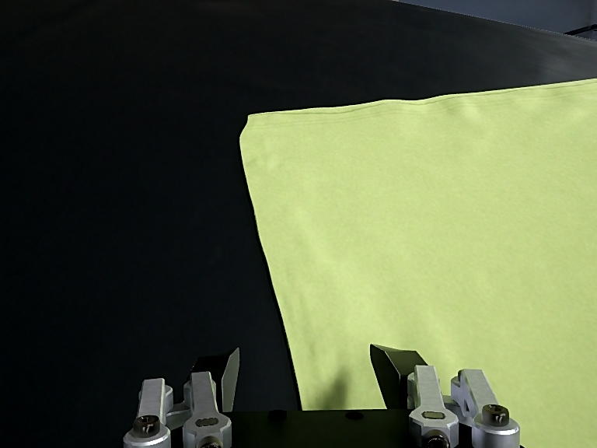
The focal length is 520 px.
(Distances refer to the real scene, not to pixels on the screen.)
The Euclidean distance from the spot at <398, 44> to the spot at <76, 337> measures 0.373 m.
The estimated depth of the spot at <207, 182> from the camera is 0.346 m.
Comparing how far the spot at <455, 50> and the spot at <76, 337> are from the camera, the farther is the spot at <455, 50>.
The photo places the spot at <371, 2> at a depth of 0.546 m.
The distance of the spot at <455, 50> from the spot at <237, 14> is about 0.219 m.
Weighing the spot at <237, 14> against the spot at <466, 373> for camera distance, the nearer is the spot at <466, 373>.
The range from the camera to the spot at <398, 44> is 0.481 m.
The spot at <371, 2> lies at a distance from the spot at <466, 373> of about 0.486 m.
